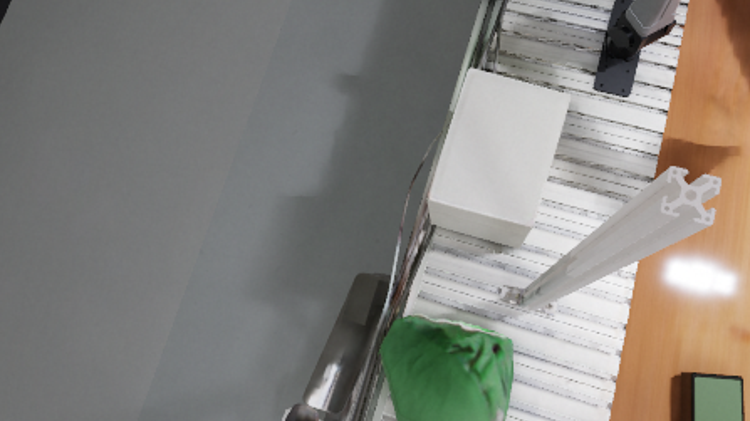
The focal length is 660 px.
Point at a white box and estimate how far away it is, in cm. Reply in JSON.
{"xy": [463, 190], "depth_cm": 102.0}
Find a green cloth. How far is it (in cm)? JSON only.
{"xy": [445, 366], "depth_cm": 108.1}
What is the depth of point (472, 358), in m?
1.082
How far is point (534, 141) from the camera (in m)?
1.026
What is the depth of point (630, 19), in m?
1.112
